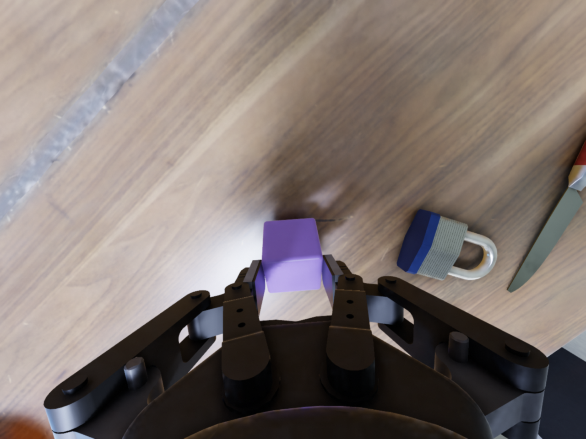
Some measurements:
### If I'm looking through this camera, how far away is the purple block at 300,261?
approximately 146 mm

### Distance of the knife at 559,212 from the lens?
approximately 202 mm

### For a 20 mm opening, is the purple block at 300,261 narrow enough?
no

